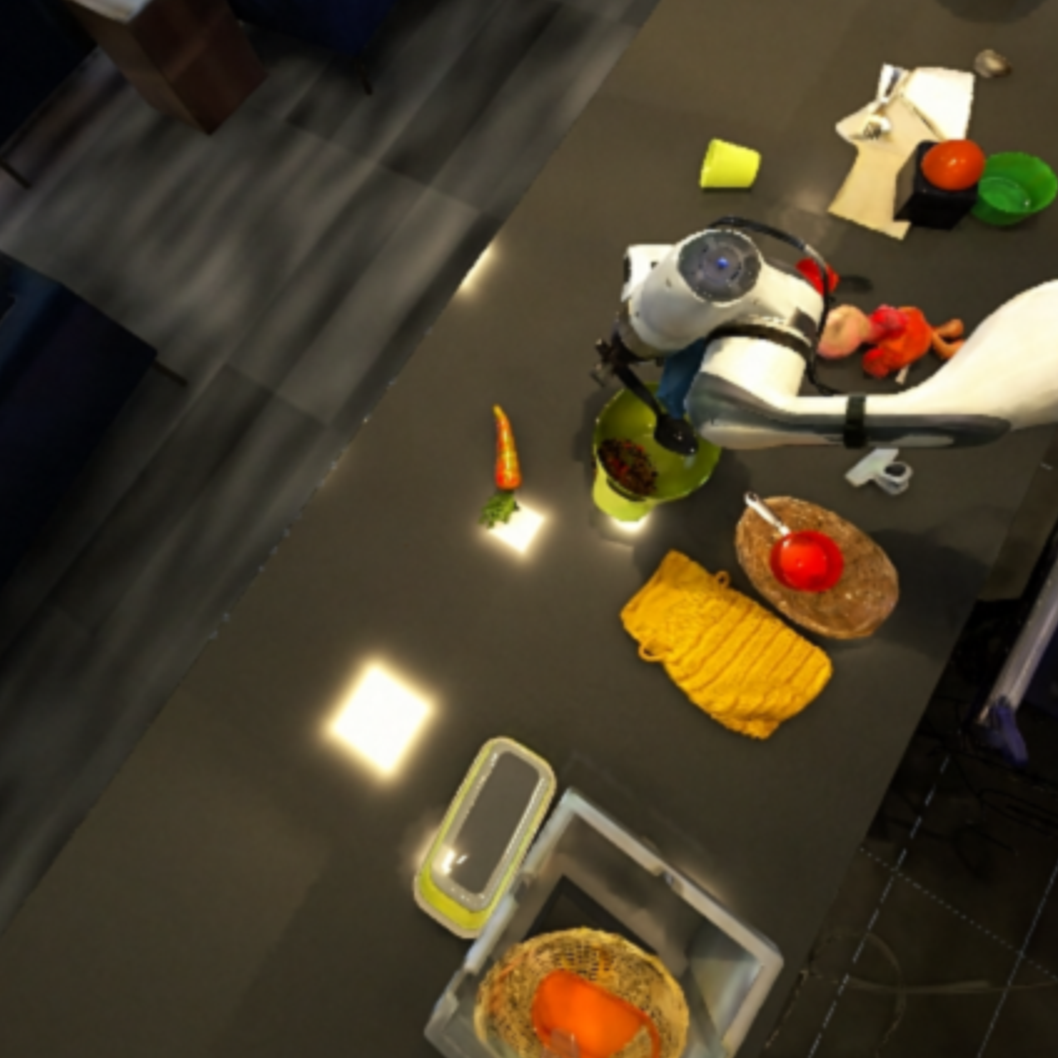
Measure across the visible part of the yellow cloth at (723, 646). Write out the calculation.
Physical size ≈ 16.8 cm
Endpoints: (686, 693), (758, 604)
Size in the image = √((758 − 686)² + (693 − 604)²) = 114 px
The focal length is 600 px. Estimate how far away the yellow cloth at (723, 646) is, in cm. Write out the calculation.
Distance = focal length × physical size ÷ size in the image = 600 × 16.8 ÷ 114 = 88.4 cm
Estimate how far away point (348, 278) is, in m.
2.265
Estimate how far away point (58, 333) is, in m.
1.686
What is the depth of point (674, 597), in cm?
90.8
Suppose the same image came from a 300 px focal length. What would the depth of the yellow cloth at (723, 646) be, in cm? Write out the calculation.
Distance = focal length × physical size ÷ size in the image = 300 × 16.8 ÷ 114 = 44.2 cm
